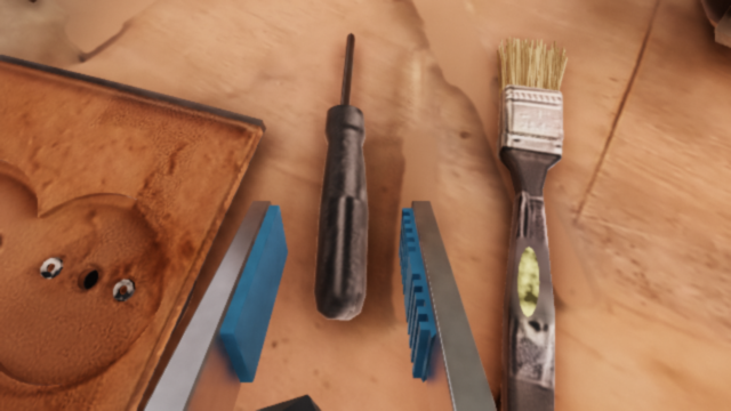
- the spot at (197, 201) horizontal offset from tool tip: 0.057 metres to the left
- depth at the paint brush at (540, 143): 0.147 metres
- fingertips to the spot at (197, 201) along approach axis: 0.019 metres
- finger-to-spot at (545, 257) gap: 0.079 metres
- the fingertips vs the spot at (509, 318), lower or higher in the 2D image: higher
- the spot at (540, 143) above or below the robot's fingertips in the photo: above
